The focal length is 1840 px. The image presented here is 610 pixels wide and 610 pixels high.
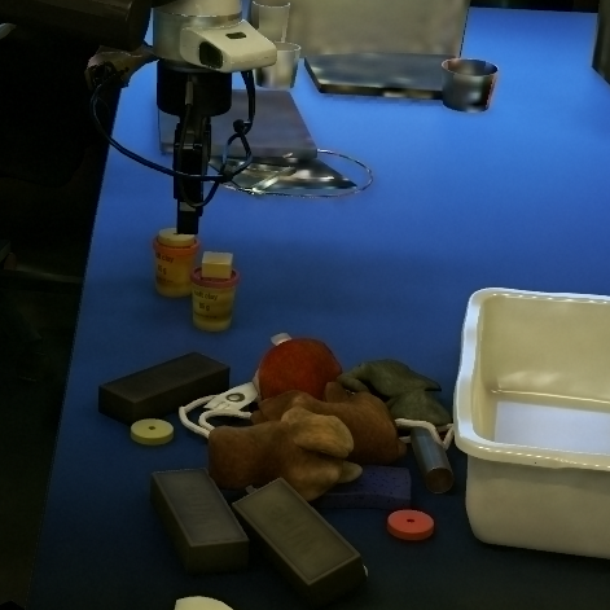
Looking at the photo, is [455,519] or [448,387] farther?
[448,387]

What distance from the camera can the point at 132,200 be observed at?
2.271m

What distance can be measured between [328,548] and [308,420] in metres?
0.159

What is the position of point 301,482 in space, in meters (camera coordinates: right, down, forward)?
(-0.003, 0.147, 1.532)

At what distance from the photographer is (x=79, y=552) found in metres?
1.458

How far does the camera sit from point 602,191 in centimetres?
243.9

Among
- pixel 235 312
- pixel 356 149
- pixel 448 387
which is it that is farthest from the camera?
pixel 356 149

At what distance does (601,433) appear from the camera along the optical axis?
1.724 metres

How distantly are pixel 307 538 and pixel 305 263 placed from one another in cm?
71.3

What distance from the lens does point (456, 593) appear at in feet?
4.722

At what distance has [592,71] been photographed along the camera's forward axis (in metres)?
3.049

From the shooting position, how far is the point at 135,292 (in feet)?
6.512

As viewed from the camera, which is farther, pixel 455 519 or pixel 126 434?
pixel 126 434

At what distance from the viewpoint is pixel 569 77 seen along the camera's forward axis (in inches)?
118.32

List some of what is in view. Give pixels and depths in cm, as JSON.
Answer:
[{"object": "orange disc", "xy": [403, 525], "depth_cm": 151.8}, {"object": "yellow disc", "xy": [141, 431], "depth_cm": 164.6}, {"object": "laptop", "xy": [343, 75], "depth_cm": 284.6}, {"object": "dark grey block", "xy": [311, 560], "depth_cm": 140.6}]

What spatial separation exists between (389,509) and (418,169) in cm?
98.6

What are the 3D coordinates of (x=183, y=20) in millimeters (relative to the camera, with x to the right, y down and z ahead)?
(-118, -275, 1773)

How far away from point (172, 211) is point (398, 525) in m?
0.816
